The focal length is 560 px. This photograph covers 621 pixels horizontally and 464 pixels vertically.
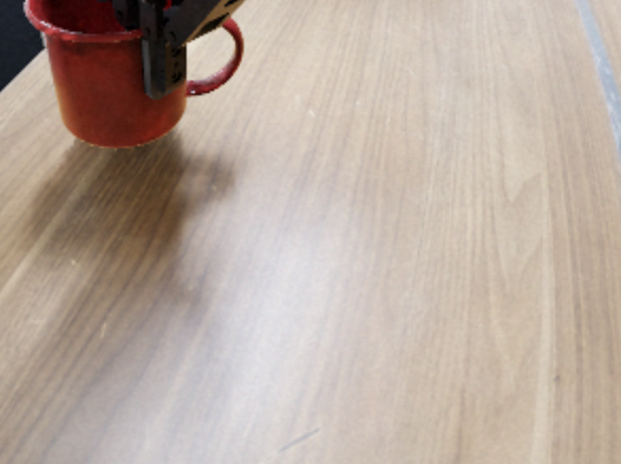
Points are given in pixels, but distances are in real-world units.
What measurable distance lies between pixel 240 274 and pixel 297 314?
3.8 centimetres

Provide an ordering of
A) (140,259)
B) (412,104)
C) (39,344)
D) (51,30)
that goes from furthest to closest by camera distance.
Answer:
(412,104) > (140,259) > (39,344) > (51,30)

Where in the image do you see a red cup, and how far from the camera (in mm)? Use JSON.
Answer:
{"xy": [102, 90], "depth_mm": 261}

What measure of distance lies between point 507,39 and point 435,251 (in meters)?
0.26

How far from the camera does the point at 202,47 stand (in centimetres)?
41.3

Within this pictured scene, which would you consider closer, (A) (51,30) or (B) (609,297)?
(A) (51,30)

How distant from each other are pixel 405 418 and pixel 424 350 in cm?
3.8

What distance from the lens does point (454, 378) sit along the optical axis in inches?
10.59

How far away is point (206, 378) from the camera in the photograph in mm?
256

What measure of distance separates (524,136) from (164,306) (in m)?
0.28

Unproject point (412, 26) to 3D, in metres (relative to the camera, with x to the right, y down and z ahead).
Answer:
(0.092, -0.176, 0.462)

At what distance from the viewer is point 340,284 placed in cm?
29.6

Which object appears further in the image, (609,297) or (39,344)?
(609,297)

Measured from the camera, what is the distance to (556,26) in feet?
1.63

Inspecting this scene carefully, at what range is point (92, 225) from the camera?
0.986ft

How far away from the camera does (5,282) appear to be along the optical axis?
270 millimetres

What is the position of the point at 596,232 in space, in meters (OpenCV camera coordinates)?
(0.187, 0.005, 0.337)

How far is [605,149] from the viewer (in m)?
0.39
